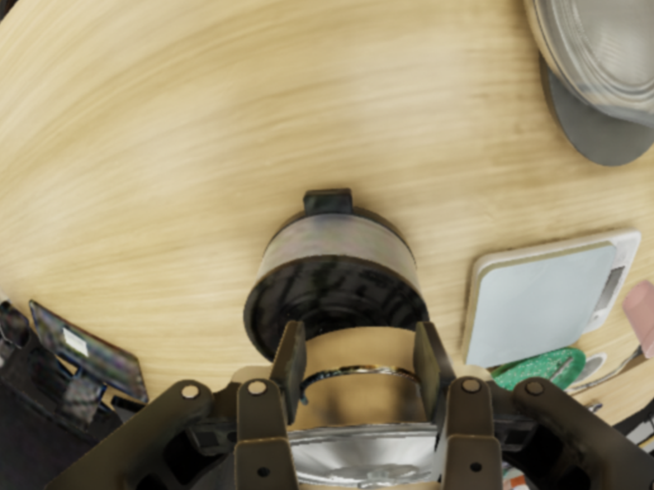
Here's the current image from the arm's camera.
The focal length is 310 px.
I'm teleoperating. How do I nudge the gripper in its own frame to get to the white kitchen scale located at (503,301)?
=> 0.129 m to the right / 0.046 m down / 0.114 m forward
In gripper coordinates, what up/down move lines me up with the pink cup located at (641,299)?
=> 0.074 m down
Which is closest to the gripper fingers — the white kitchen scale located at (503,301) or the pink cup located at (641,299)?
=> the white kitchen scale
